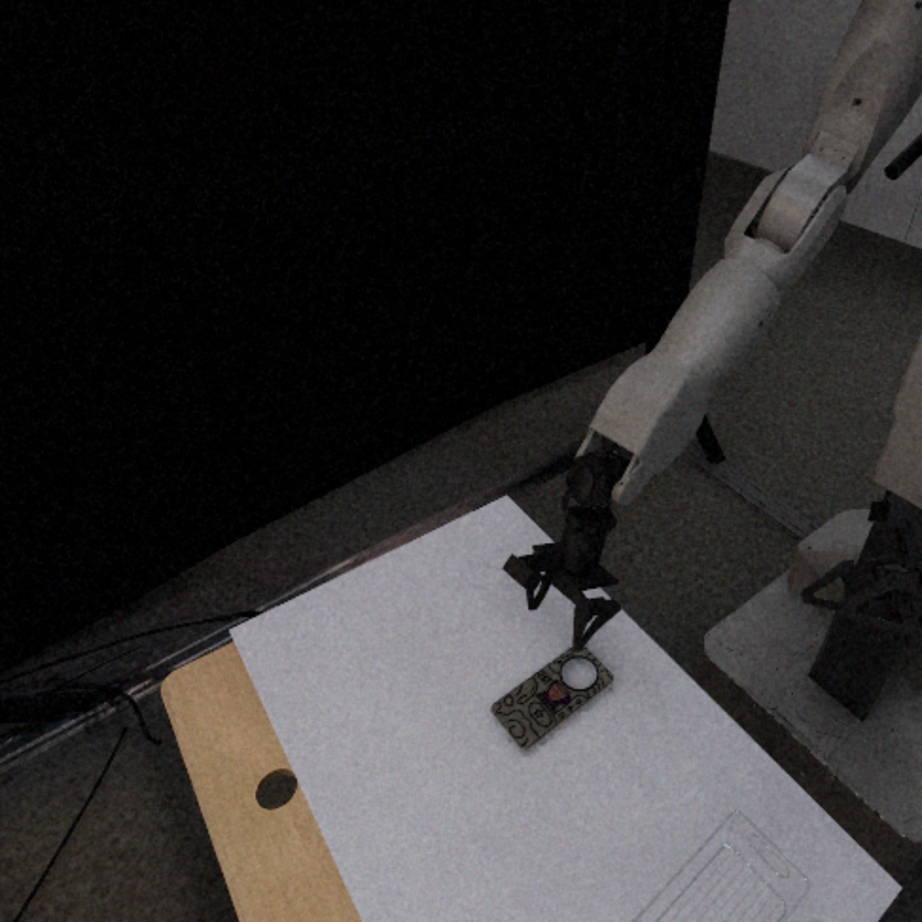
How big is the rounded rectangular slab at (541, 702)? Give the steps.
True size ≈ 16.4 cm
Edge pixels: (505, 732), (598, 658)
Apparent size = √((598 − 505)² + (732 − 658)²) = 119 px
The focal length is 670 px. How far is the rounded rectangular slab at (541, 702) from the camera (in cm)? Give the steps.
Depth = focal length × true size ÷ apparent size = 670 × 16.4 ÷ 119 = 92.3 cm
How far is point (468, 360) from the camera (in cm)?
218.2
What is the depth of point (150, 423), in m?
1.576
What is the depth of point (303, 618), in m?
1.024
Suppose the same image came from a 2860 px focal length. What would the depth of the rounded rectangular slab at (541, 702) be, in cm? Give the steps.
Depth = focal length × true size ÷ apparent size = 2860 × 16.4 ÷ 119 = 394.2 cm
